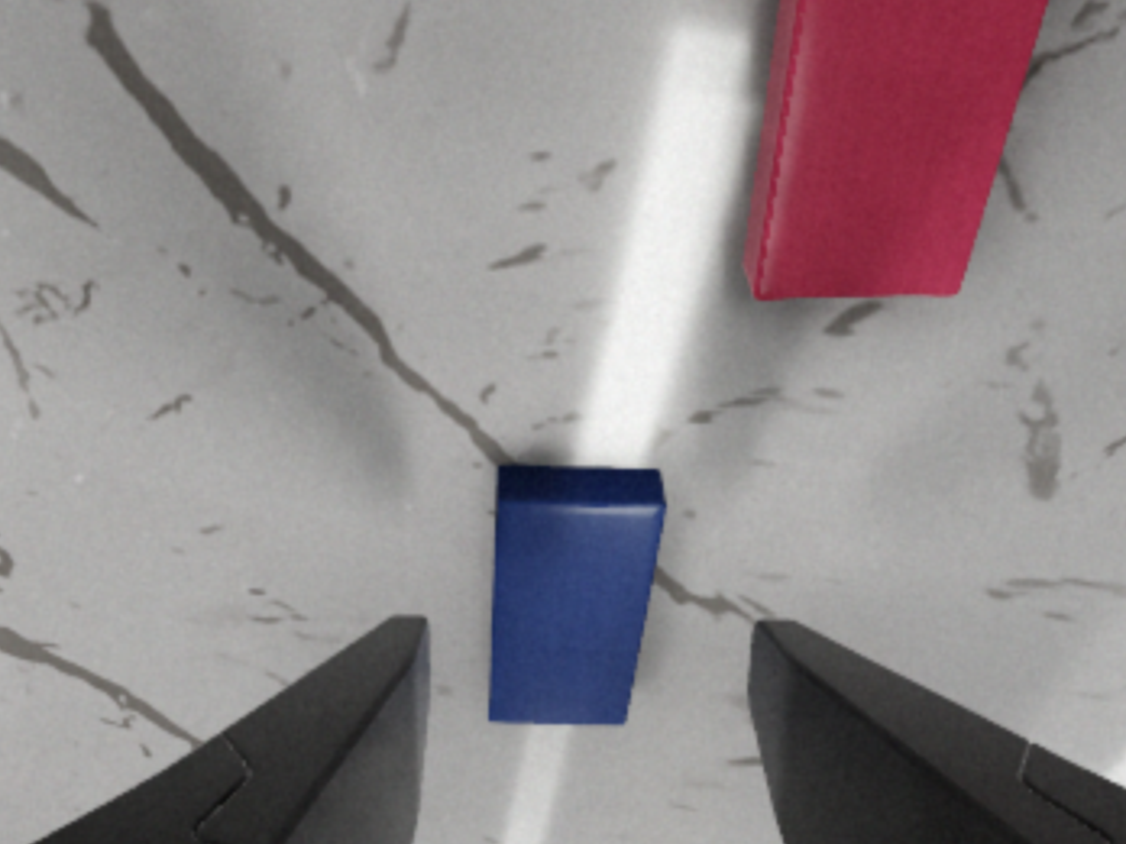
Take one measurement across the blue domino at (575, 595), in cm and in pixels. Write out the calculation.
Actual size ~ 2.0 cm
Edge pixels: (491, 592), (650, 598)
Size in the image = sqrt((650 - 491)**2 + (598 - 592)**2) = 159 px
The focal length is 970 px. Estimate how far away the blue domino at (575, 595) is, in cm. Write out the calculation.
Distance from the camera = focal length * actual size / size in the image = 970 * 2.0 / 159 = 12.2 cm
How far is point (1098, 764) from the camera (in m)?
0.15
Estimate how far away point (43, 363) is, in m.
0.11
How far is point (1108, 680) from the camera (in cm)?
14.1
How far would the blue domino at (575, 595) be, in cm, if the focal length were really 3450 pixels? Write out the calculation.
Distance from the camera = focal length * actual size / size in the image = 3450 * 2.0 / 159 = 43.4 cm
